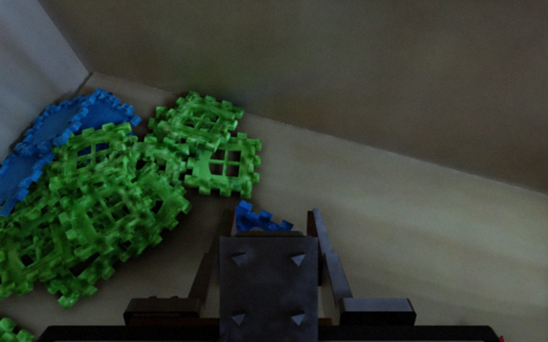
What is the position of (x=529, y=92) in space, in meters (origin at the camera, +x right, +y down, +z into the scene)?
(0.135, -0.041, 0.175)

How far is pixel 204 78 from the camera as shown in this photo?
253 millimetres

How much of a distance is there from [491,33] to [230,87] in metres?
0.166

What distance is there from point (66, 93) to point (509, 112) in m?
0.327

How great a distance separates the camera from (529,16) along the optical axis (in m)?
0.143

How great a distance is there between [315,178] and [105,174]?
0.478 ft

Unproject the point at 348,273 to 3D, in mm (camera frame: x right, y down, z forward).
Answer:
(49, 67, 216)

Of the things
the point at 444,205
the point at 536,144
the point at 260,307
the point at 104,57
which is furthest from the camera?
the point at 104,57

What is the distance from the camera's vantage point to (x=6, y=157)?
24.6 cm

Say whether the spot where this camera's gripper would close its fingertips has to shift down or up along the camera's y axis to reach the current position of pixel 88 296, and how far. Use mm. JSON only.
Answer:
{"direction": "down", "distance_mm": 49}

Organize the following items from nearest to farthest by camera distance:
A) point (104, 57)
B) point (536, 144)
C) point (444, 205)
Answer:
point (536, 144) → point (444, 205) → point (104, 57)

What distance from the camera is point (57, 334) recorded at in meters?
0.101

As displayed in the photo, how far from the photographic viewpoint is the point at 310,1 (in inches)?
6.68

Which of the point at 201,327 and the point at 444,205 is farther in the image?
the point at 444,205

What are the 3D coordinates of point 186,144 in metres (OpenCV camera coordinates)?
(-0.065, -0.019, 0.247)

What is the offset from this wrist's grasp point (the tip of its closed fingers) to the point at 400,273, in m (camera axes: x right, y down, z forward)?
(0.084, 0.037, 0.018)

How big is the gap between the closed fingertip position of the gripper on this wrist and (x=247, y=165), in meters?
0.062

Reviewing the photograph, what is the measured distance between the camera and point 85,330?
0.103 meters

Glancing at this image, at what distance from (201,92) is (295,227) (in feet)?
0.437

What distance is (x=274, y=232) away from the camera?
105mm

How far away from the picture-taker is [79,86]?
0.965 feet

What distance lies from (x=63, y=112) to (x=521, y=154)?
32.5 cm

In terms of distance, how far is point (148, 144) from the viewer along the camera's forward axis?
250 millimetres

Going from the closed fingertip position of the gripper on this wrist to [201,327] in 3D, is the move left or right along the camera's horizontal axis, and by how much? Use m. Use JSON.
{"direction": "left", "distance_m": 0.021}

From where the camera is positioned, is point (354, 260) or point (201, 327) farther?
point (354, 260)

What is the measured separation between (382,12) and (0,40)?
9.53 inches

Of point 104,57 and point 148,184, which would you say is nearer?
point 148,184
